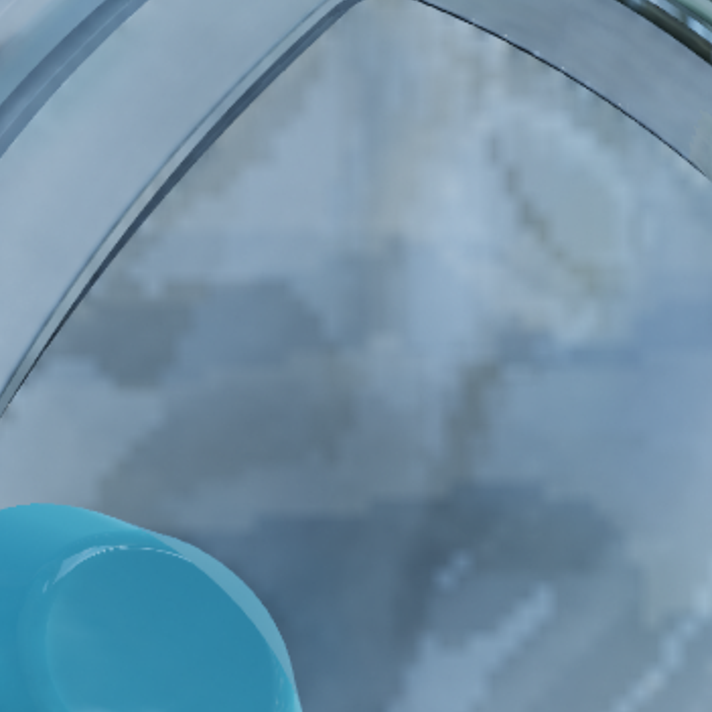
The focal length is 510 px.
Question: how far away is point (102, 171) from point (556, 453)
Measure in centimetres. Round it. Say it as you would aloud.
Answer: Nineteen centimetres.

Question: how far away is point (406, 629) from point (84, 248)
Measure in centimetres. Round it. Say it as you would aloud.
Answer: Seventeen centimetres.

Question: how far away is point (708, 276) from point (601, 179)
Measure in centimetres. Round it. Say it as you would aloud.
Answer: Five centimetres.

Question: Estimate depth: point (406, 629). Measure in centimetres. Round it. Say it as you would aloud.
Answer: Thirteen centimetres.

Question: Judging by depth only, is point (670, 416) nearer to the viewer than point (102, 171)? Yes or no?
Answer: Yes.

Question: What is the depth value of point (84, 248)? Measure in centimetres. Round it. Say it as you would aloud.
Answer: Seventeen centimetres.

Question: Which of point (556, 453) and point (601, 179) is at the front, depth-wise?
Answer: Point (556, 453).

